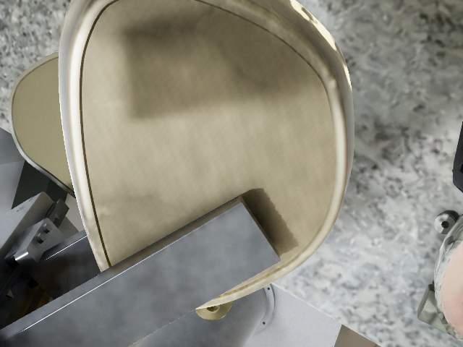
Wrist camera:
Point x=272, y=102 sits 3.9cm from the gripper's fingertips.
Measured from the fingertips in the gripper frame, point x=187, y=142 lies 0.9cm left, 1.4cm down and 3.6cm forward.
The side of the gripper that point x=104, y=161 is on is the left.
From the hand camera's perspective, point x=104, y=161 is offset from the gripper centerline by 1.9cm down.
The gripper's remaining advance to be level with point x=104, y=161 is 3.6cm.
